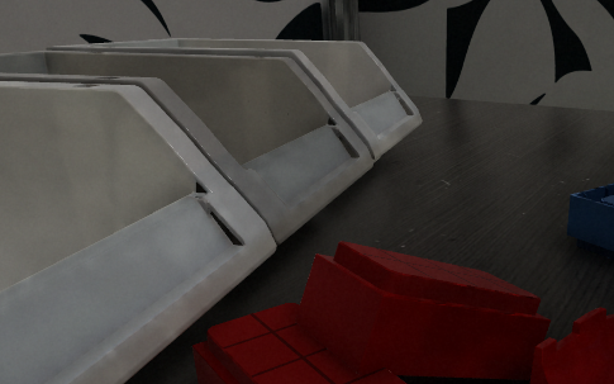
1. i need the depth for the white container at x=8, y=260
(in m)
0.240
2. distance from point x=163, y=281 to the white container at x=8, y=260? (in m)
0.096
3. Depth reading at point x=588, y=378? (in m)
0.152
4. Give me the depth of point x=163, y=281. (in m)
0.170
5. Hey, which is nearer the camera, point x=51, y=160 or point x=153, y=29?
point x=51, y=160
6. Nearer to camera: point x=48, y=308, or point x=503, y=10?
point x=48, y=308
7. Estimate the camera's range to point x=127, y=259. (in m)
0.165
